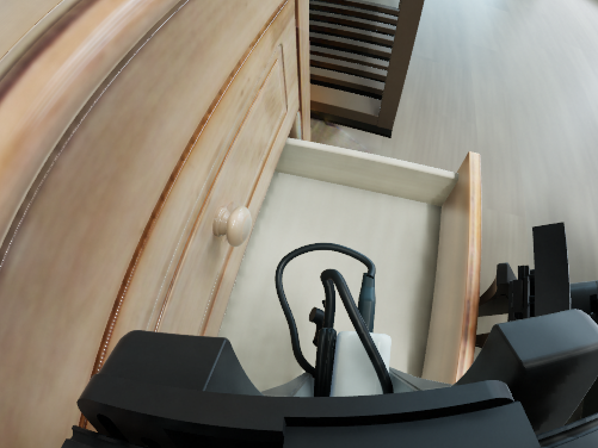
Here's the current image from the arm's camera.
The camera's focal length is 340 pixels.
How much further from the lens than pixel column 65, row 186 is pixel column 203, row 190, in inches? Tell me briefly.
4.3 inches farther.
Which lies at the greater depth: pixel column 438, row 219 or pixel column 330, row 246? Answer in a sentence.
Pixel column 438, row 219 is further.
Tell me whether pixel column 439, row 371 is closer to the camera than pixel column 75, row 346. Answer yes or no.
no
